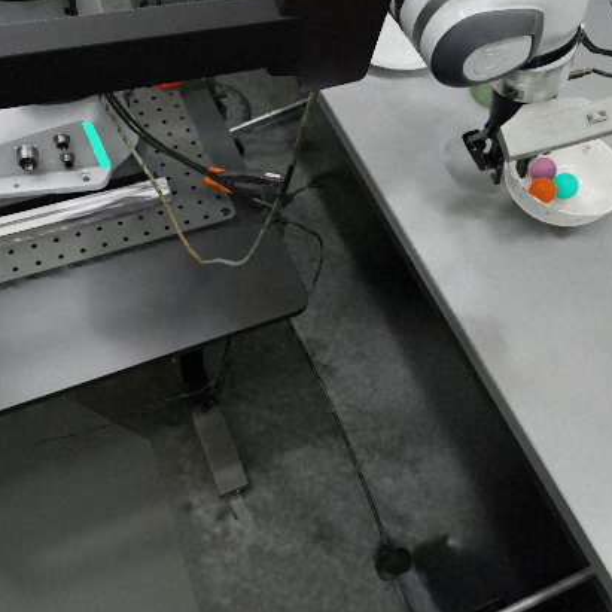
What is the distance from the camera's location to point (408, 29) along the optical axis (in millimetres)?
622

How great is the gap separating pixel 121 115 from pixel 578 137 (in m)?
0.493

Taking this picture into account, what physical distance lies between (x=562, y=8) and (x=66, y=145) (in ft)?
1.771

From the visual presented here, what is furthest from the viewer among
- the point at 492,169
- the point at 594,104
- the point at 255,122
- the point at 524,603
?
the point at 255,122

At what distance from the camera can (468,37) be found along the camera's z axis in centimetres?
56.4

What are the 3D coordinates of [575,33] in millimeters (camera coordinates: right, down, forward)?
(280, -285, 622)

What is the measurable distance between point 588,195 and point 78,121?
28.45 inches

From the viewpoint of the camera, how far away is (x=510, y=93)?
670mm

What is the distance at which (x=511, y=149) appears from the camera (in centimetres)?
66.1

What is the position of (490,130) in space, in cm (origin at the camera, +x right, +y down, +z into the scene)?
(23.1, -22.3, 75.8)

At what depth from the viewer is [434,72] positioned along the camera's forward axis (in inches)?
23.84

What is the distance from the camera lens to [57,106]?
661mm

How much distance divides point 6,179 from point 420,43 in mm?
494

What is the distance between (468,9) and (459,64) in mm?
49

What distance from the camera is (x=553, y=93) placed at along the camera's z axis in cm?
67.2

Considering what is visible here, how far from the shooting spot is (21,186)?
0.716 meters

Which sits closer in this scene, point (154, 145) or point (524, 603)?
point (154, 145)

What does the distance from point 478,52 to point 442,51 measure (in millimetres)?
34

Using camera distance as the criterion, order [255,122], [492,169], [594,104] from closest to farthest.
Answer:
[594,104]
[492,169]
[255,122]

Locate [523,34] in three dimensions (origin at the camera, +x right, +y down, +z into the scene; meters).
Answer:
(0.206, -0.258, 0.567)

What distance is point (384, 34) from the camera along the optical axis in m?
1.098
